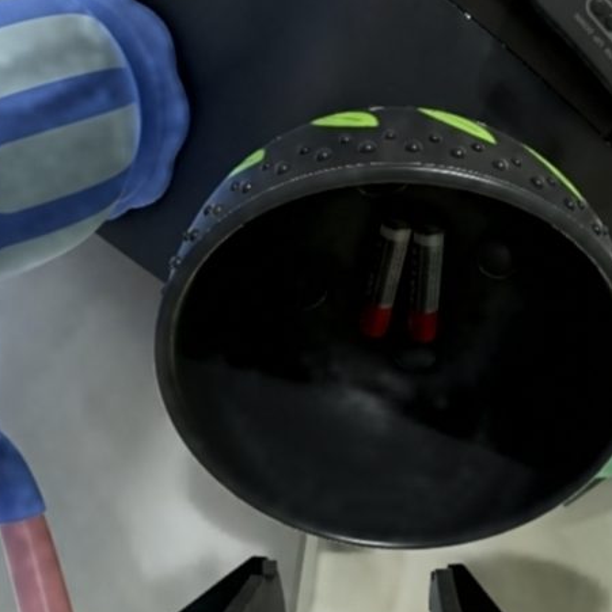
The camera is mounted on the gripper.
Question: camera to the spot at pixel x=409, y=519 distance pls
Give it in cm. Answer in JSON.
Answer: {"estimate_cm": 15.2}

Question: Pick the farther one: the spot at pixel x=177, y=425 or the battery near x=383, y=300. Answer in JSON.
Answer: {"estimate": "battery near x=383, y=300"}

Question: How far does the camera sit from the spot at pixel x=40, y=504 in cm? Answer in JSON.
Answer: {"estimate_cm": 11.6}

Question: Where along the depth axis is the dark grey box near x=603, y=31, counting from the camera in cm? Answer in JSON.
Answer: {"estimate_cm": 14.1}

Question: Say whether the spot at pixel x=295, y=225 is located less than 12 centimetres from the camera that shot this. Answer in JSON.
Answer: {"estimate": false}

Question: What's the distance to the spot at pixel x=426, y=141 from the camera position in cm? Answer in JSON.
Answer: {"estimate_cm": 9.2}

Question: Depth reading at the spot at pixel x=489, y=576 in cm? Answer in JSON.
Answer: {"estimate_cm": 29.3}

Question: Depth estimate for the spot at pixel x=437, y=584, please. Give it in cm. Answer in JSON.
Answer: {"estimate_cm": 6.3}

